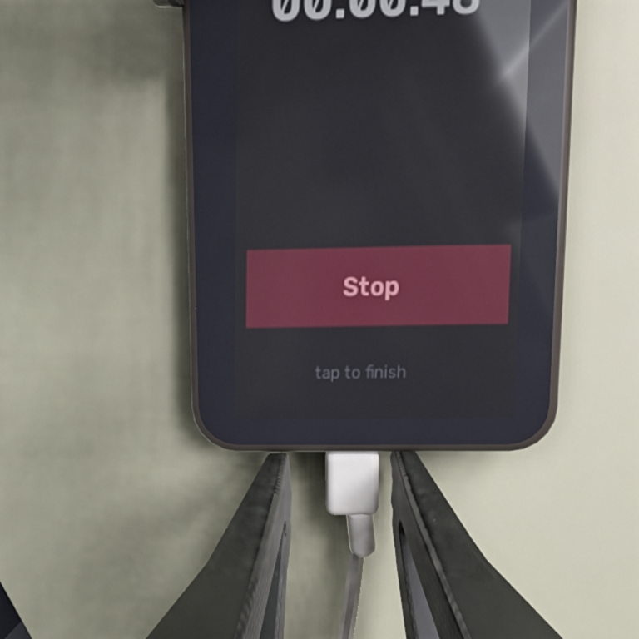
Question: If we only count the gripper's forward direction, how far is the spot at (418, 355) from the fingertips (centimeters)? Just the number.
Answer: 0.7

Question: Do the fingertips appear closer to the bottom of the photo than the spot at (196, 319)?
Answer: yes

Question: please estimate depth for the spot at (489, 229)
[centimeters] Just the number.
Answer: 8.6

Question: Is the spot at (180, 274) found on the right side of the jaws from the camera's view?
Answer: no

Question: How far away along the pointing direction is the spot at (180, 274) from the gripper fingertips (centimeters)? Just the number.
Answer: 3.4

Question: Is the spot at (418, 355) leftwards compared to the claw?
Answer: no

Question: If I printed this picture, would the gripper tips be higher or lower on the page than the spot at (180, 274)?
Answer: lower

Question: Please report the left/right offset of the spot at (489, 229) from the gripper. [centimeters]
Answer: right 3.2

